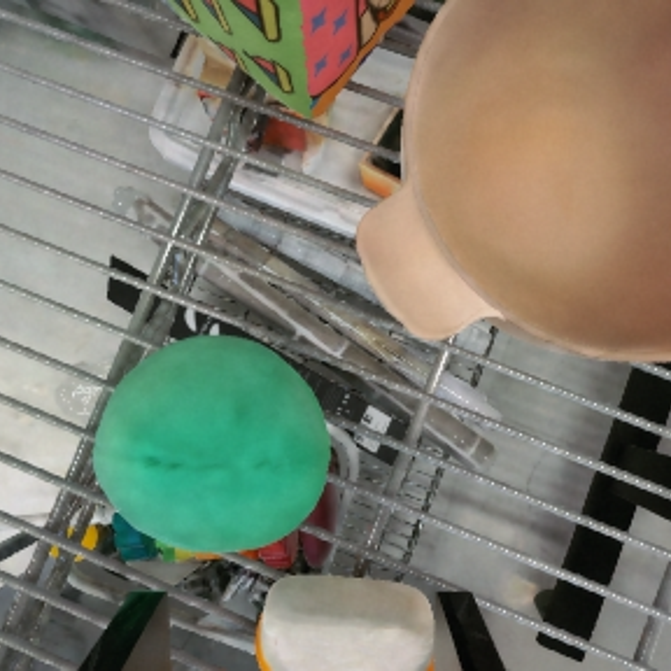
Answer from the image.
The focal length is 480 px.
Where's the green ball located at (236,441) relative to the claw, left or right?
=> Left.
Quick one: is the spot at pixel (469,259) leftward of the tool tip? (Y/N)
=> N.
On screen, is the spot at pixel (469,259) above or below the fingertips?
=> Above.
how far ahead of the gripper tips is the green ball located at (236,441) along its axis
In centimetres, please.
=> 1.9cm.
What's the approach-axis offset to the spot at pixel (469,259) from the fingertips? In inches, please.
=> 2.7in.
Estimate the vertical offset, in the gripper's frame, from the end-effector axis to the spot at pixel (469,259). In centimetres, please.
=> Up by 8.6cm.
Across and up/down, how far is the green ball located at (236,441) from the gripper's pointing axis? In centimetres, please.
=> Left by 1.9cm, up by 3.6cm.
